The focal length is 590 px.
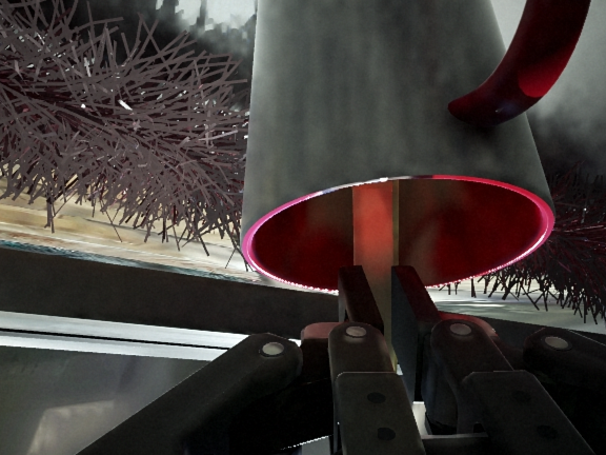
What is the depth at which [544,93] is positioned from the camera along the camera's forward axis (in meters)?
0.12

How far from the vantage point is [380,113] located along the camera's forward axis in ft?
0.45

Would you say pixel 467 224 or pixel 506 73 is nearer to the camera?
pixel 506 73

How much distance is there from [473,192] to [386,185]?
0.127ft

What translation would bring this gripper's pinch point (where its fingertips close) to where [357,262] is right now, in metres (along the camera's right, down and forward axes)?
(-0.005, -0.010, -0.003)

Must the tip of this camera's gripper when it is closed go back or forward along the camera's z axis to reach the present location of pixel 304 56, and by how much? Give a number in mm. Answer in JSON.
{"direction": "back", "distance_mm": 21}

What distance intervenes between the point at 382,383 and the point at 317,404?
0.085 feet

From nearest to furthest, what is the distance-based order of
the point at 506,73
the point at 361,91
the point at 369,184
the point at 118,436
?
the point at 118,436
the point at 506,73
the point at 361,91
the point at 369,184

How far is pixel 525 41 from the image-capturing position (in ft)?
0.38

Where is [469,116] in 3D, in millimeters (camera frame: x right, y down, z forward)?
(37, -25, 132)

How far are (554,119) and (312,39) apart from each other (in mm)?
201

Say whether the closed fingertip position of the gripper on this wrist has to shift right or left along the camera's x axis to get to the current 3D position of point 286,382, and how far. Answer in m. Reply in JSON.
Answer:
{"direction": "left", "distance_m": 0.024}

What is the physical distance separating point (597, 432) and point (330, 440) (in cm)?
5.6

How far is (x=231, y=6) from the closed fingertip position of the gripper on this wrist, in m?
0.13

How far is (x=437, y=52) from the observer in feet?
0.47

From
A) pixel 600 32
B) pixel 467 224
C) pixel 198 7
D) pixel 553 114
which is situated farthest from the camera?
pixel 553 114

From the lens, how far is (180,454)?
0.299 feet

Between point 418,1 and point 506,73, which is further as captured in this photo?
point 418,1

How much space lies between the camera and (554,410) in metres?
0.09

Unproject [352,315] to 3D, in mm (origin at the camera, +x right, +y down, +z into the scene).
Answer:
(12, 21, 141)

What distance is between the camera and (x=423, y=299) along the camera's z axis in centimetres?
14.6

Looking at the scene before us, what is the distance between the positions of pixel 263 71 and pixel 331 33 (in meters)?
0.03

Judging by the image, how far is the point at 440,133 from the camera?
5.22 inches

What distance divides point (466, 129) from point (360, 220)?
47mm

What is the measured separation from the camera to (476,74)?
14.5 cm

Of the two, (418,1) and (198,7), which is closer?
(418,1)

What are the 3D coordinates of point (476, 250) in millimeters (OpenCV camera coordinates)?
(57, 7, 193)
